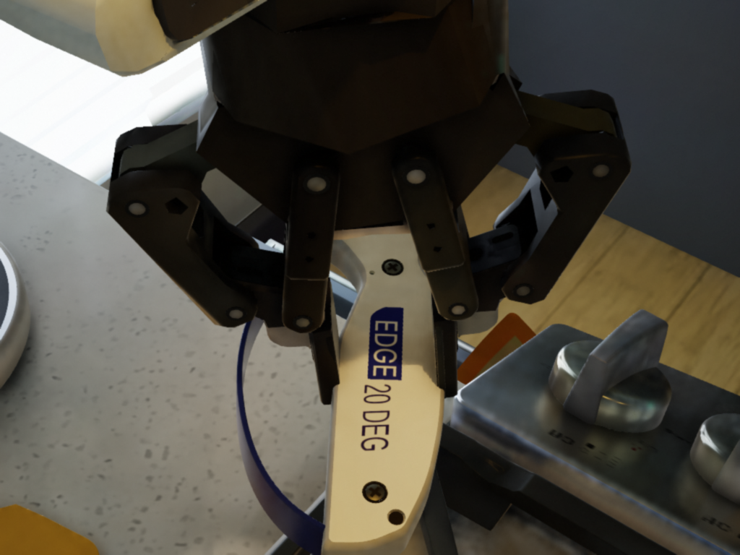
Report the depth difference of the range knob at pixel 595,380 with respect to the spot at 181,39. Answer in inches. 12.6 inches
Report the depth difference of the spot at 561,1 with respect to the spot at 405,196. Answer in inches. 60.6 inches
Report the depth difference of the spot at 589,6 with respect to the spot at 329,357. Answer in inches. 57.5 inches
Could you figure out which of the spot at 401,463 and the spot at 0,404 is farther away? the spot at 0,404
what's the real distance the spot at 589,6 to the range knob at pixel 595,380
Answer in inches. 54.4 inches
What's the distance between the spot at 401,463 and the spot at 561,1? Answer in inches. 62.1 inches
